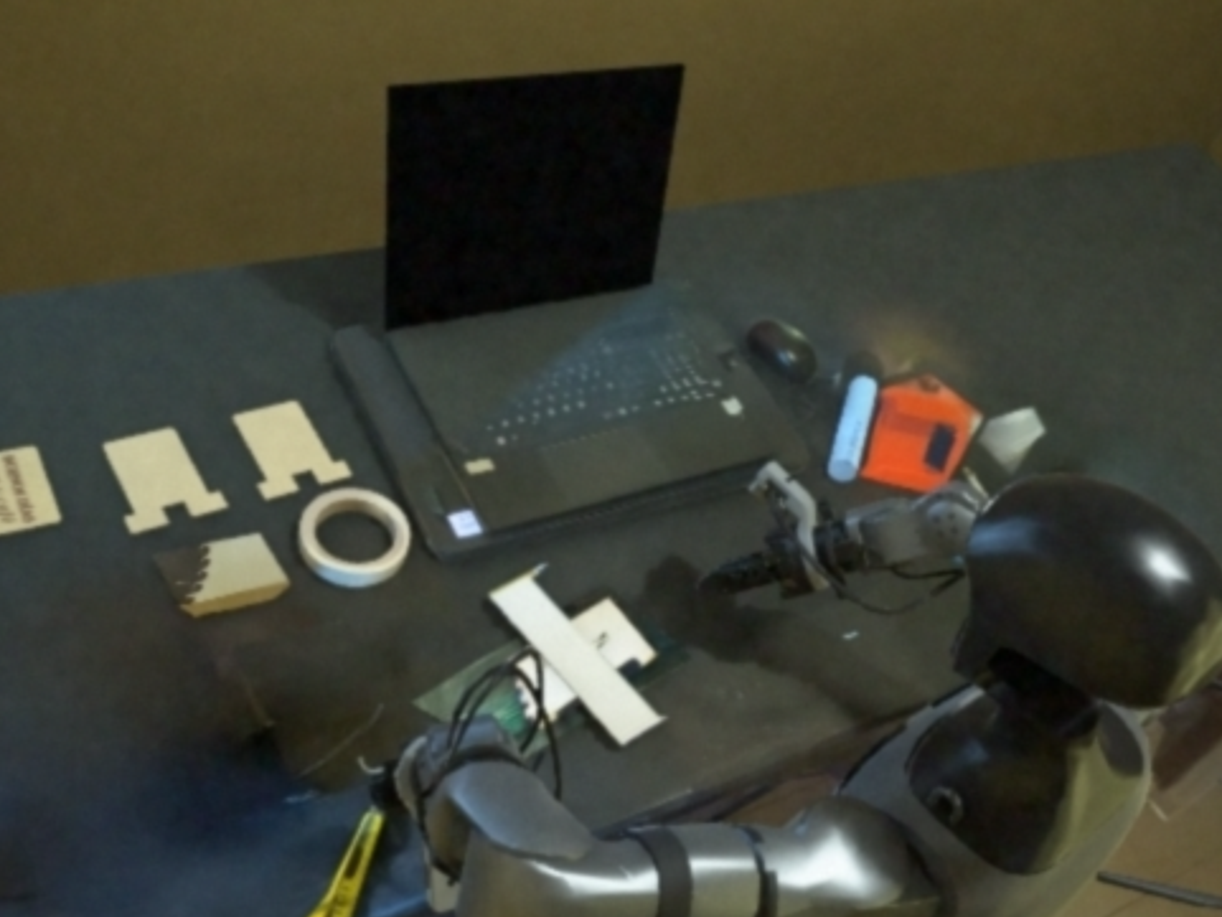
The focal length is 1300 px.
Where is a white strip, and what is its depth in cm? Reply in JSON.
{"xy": [560, 641], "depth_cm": 116.9}
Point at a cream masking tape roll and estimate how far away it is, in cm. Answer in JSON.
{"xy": [364, 577], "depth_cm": 115.8}
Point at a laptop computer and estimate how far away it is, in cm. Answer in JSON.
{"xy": [580, 161], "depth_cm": 132.4}
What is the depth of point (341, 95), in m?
1.980
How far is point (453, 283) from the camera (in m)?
1.327
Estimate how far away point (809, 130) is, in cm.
257.7
